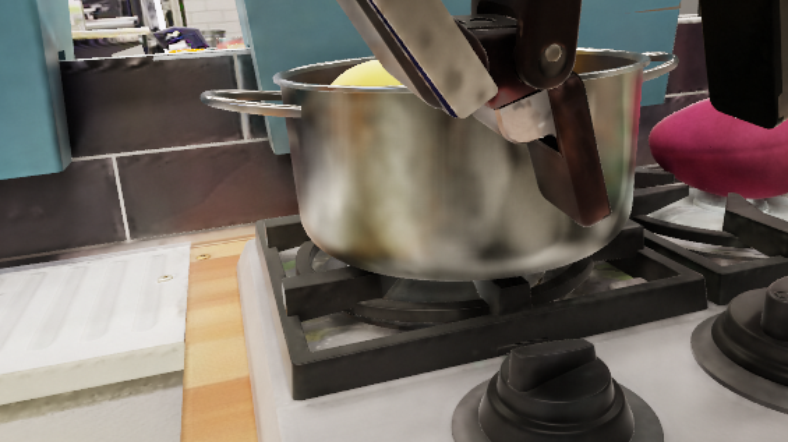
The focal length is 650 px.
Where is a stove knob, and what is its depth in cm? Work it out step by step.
Pixel: (582, 418)
Edges: (480, 421), (623, 392)
Span in pixels = √((623 - 480)² + (421 - 392)²) = 146 px
Real span ≈ 3.5 cm
Depth = focal length · real span / span in pixels = 650 · 3.5 / 146 = 15.6 cm
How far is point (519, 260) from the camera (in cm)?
18.6
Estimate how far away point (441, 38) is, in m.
0.110
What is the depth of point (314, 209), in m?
0.207
